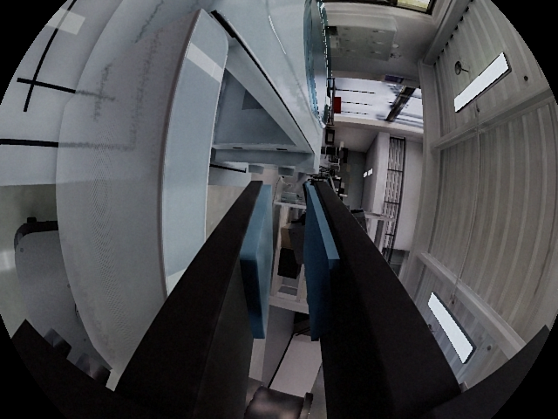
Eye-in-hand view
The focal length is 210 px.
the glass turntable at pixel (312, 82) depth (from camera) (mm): 203
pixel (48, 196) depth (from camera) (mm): 481
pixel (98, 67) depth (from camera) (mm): 110
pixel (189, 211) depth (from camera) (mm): 88
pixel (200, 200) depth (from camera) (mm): 95
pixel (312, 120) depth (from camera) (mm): 335
